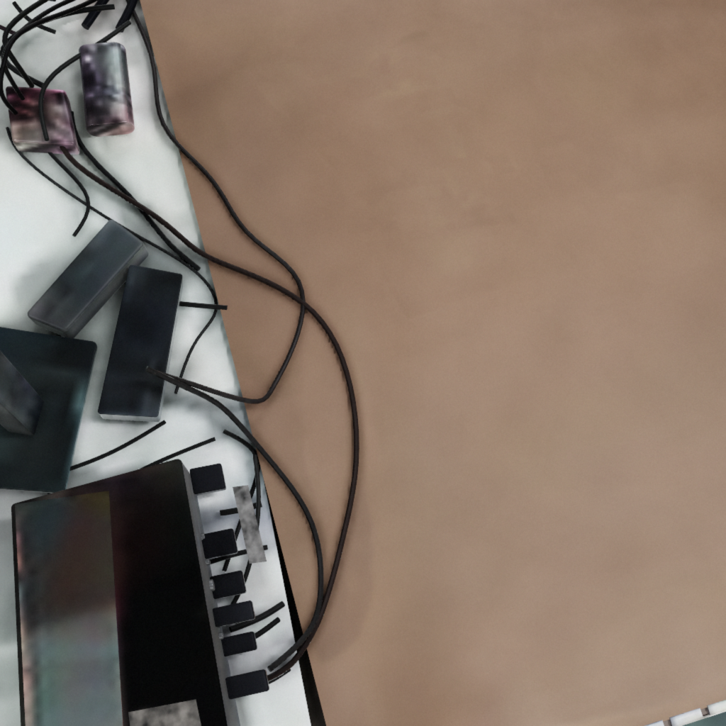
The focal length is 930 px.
<question>Figure out whether the spot at pixel (684, 25) or the black box at (142, 389) is nearer the camera.</question>
<answer>the black box at (142, 389)</answer>
<question>camera to the computer at (115, 598) distance pls</question>
<answer>788 mm</answer>
<question>How far away does the spot at pixel (162, 174) sit from the point where this was shot?</question>
<answer>1006 mm</answer>
<question>From where this photo was taken, how far away is the spot at pixel (679, 554)?</question>
<answer>927 mm</answer>
<question>Now find how far the black box at (142, 389) is from the computer at (115, 598).</question>
<answer>211 mm</answer>
<question>2000 mm: is the spot at pixel (52, 64) farther than that from the camera? (Y/N)</question>
<answer>N</answer>
